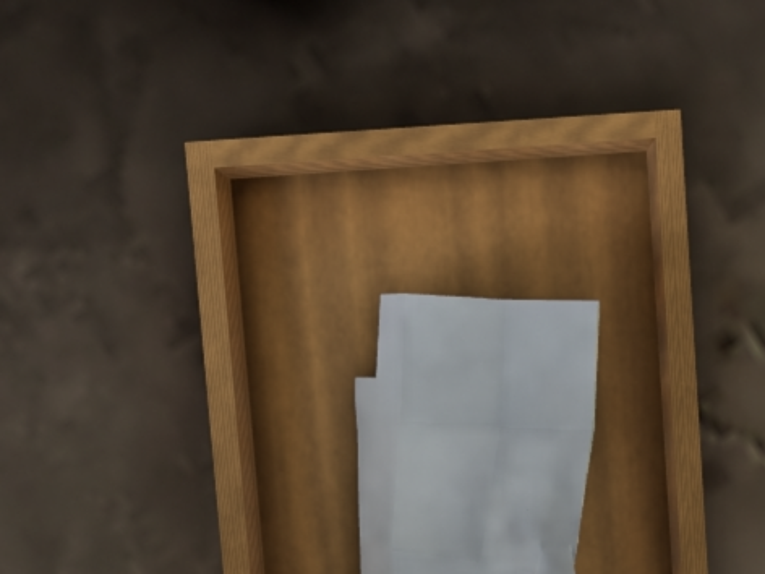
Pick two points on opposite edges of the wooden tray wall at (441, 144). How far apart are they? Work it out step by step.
Actual size: about 13.4 cm
Opposite edges: (214, 160), (657, 130)
Size in pixels = sqrt((657 - 214)^2 + (160 - 130)^2) = 444 px
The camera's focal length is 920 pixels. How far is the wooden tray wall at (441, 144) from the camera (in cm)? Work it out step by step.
Distance = focal length * actual size / size in pixels = 920 * 13.4 / 444 = 27.8 cm
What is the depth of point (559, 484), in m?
0.245
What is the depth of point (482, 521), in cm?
25.7
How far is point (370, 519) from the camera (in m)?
0.288
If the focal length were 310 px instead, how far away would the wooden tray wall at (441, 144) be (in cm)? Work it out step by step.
Distance = focal length * actual size / size in pixels = 310 * 13.4 / 444 = 9.4 cm
